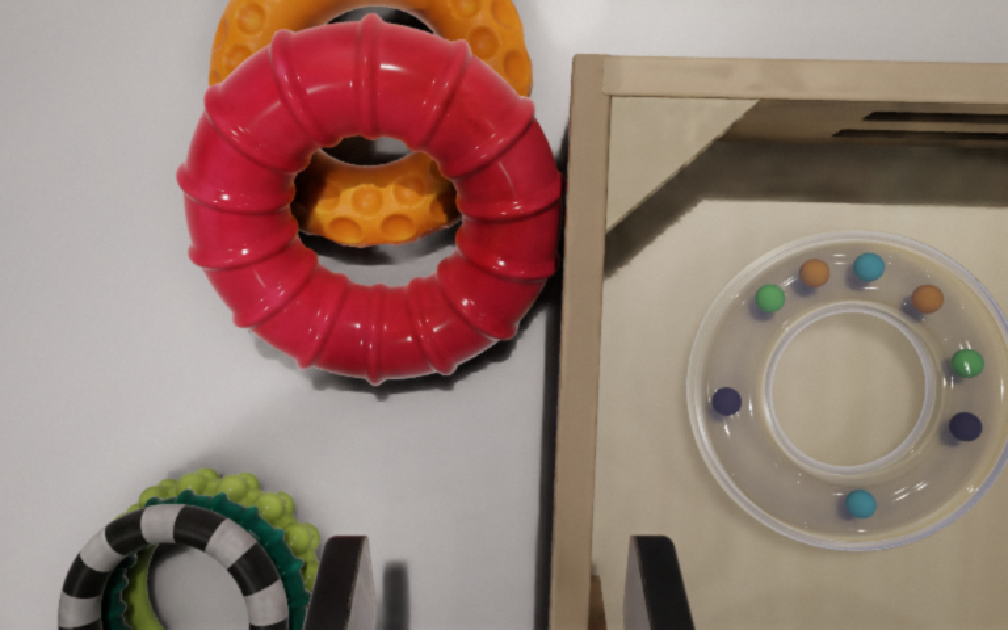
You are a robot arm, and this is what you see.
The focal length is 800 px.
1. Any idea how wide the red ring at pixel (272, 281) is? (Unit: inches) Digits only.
3.5
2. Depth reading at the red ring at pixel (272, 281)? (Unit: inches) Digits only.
7.8
